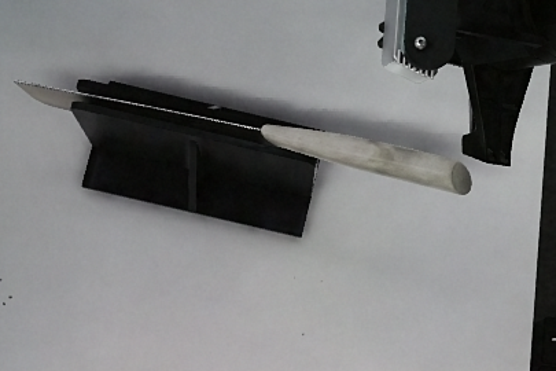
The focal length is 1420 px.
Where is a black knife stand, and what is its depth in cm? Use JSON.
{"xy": [246, 197], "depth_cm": 99.6}
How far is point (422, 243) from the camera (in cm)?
100.7
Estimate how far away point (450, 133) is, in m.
1.023
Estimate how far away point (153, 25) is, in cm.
102.0
